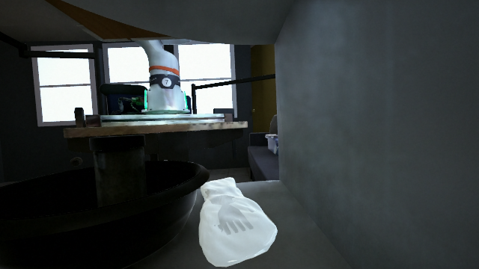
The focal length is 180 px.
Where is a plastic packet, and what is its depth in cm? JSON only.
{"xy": [226, 228], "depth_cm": 15.4}
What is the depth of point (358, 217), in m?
0.113
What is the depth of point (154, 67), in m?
0.700
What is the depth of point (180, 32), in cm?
26.7
